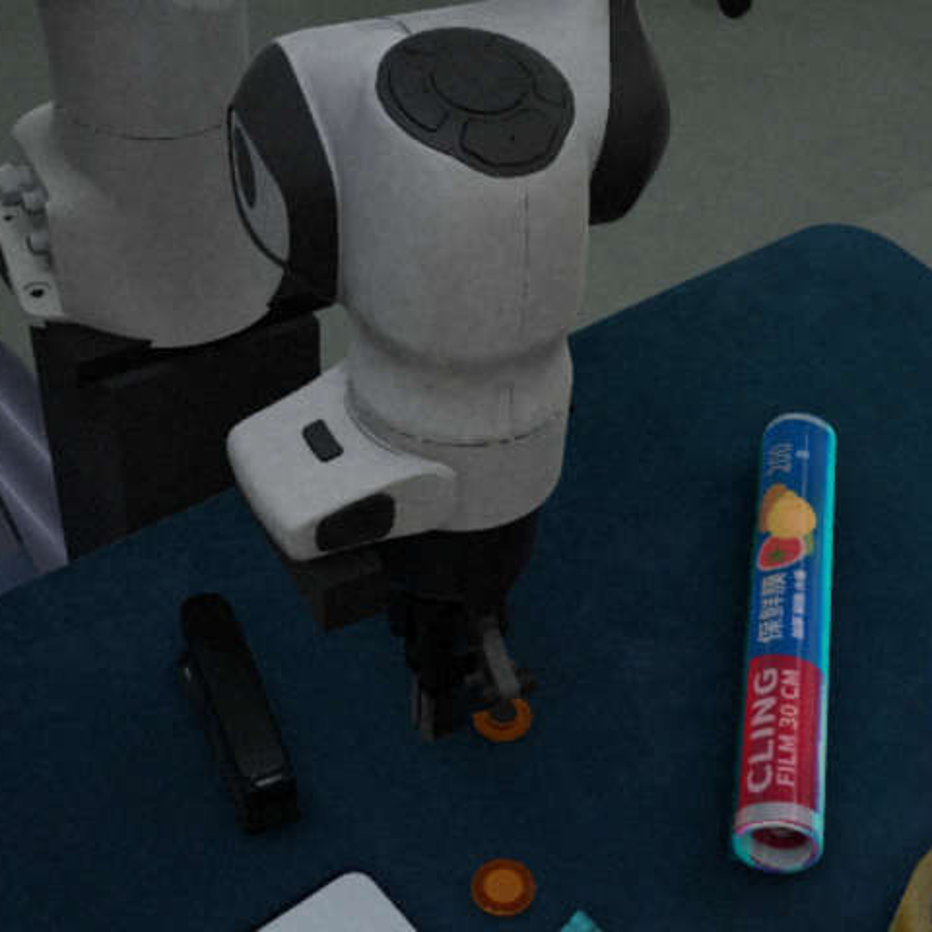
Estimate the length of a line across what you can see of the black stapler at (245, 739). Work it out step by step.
Physical size ≈ 12.4 cm
Endpoints: (189, 598), (280, 826)
Size in the image = √((280 - 189)² + (826 - 598)²) = 245 px
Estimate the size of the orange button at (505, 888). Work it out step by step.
Physical size ≈ 2.9 cm
Endpoints: (471, 888), (533, 888)
Size in the image = 533 - 471 = 62 px
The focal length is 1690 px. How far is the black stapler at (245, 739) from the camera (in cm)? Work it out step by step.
Depth = focal length × physical size / size in the image = 1690 × 12.4 / 245 = 85.5 cm
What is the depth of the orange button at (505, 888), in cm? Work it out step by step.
Depth = focal length × physical size / size in the image = 1690 × 2.9 / 62 = 79.0 cm
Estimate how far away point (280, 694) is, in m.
0.878
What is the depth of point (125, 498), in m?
1.086
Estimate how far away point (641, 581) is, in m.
0.971
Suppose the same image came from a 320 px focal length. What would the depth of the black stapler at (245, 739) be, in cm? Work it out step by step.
Depth = focal length × physical size / size in the image = 320 × 12.4 / 245 = 16.2 cm
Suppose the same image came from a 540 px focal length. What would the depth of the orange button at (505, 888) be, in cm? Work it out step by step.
Depth = focal length × physical size / size in the image = 540 × 2.9 / 62 = 25.3 cm
